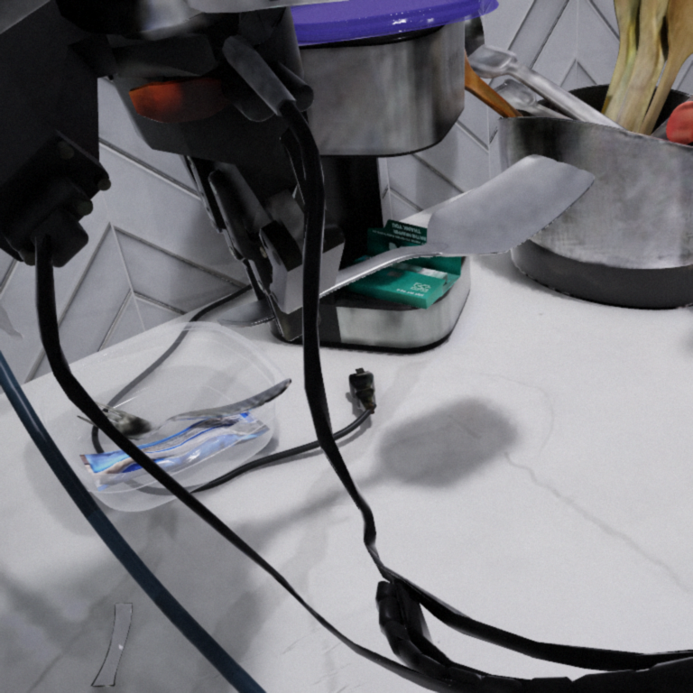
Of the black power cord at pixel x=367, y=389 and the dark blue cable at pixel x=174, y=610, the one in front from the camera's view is the dark blue cable.
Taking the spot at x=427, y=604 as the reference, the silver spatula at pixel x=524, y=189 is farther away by 0.264 m.
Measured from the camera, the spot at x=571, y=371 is 0.616 m away.
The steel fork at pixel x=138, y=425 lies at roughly 0.617 m from the camera.
